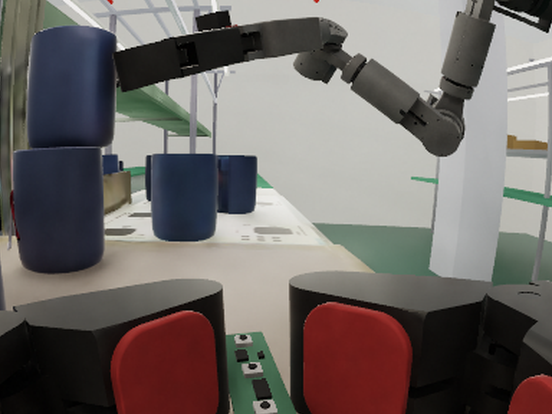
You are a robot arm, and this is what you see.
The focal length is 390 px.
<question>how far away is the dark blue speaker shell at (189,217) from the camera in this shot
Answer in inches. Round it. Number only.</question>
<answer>19</answer>
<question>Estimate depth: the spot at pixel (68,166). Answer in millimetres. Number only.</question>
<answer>304</answer>
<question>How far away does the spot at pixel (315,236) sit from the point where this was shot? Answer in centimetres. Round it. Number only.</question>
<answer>58</answer>
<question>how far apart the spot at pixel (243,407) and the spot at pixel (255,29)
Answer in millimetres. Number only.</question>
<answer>409</answer>
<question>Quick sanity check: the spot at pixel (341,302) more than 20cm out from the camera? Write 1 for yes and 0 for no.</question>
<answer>0</answer>
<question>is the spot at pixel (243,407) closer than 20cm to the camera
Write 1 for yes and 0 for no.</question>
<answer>1</answer>
